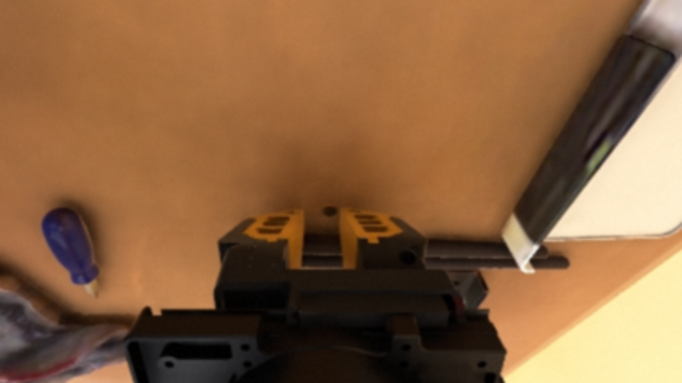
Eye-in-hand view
gap fingertips pixel (611, 217): 0.181 metres
forward distance from the gripper tips along the gripper's axis to the long black antenna at (487, 249): 0.014 metres
the long black antenna at (487, 249) horizontal offset from tool tip: Right: 0.105 metres
planar TCP move to pixel (80, 323): Left: 0.183 metres / down: 0.111 metres
